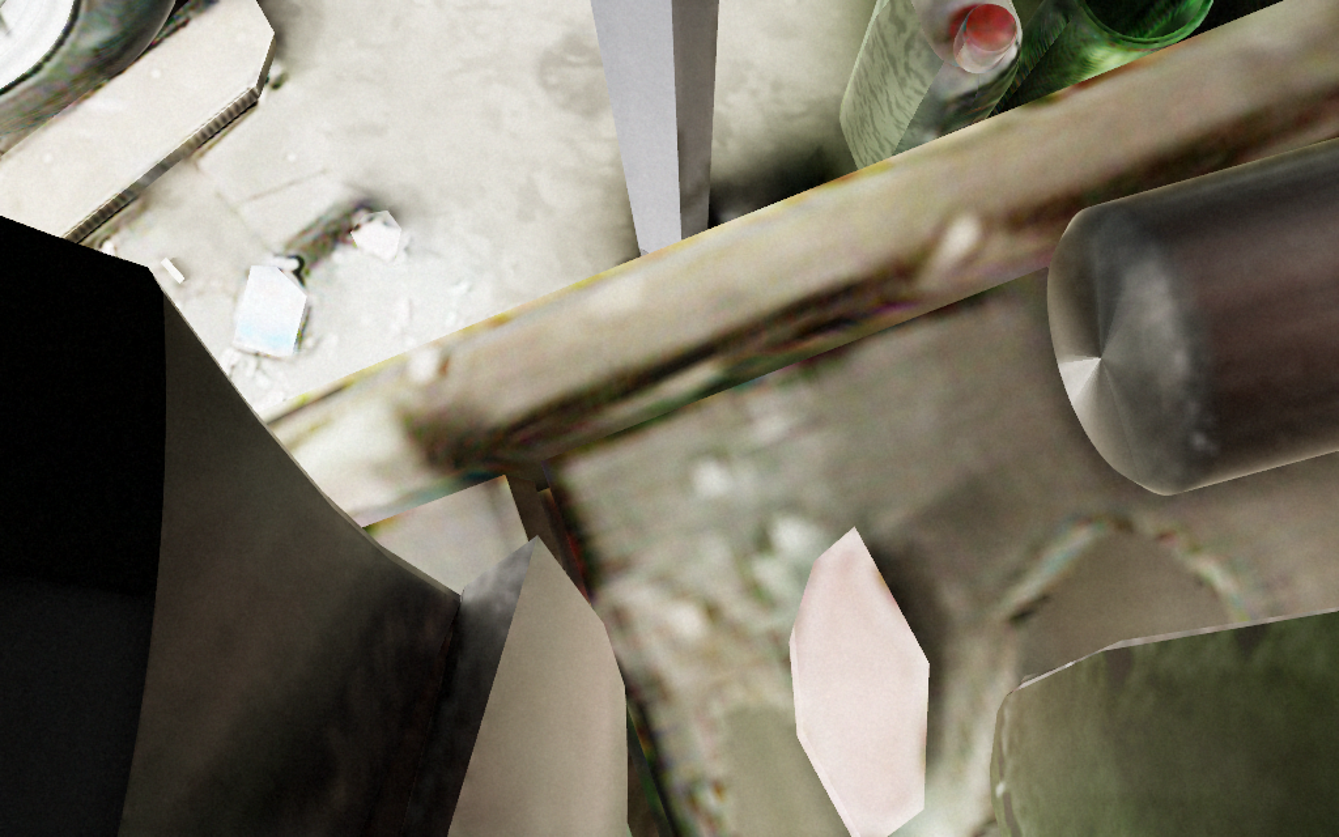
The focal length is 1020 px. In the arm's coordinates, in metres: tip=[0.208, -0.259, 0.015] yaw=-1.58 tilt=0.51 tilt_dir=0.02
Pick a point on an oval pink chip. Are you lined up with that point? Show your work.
Oval pink chip: at (874, 727)
Going straight down, the gripper lands at: (779, 631)
Gap right in the picture ≈ 0.009 m
Gap up in the picture ≈ -0.009 m
Picture right, in the arm's axes = (cos(yaw), sin(yaw)) = (cos(-1.58), sin(-1.58)) = (-0.009, -1.000)
Picture up, in the arm's axes = (-sin(yaw), cos(yaw)) = (1.000, -0.009)
Move = gap right × picture right + gap up × picture up = 0.009 × (-0.009, -1.000) + (-0.009) × (1.000, -0.009) = (-0.009, -0.009) m
Target = tip + move = (0.208, -0.259) + (-0.009, -0.009) = (0.199, -0.268) m
Length of the move = √((-0.009)² + (-0.009)²) = 0.013 m
Lined up (within 0.02 m)? 0.013 < 0.02, so yes
